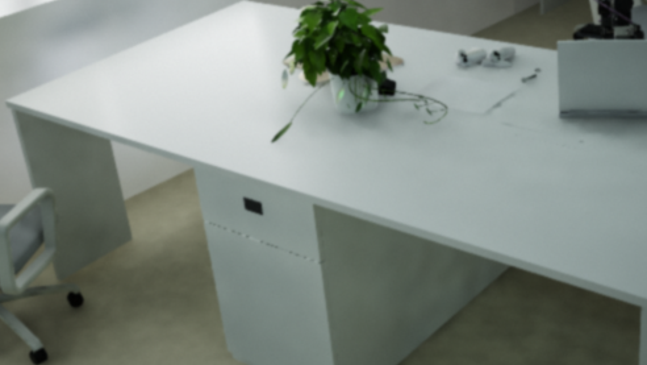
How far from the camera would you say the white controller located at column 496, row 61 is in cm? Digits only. 335
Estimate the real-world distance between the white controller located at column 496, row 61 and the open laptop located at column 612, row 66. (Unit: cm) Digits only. 59
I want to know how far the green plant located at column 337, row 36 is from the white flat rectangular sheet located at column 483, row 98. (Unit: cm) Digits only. 50
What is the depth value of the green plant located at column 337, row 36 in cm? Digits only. 301
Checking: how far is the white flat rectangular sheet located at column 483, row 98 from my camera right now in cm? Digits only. 315
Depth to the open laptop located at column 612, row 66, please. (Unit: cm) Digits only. 281
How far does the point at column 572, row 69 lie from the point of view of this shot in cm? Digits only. 284
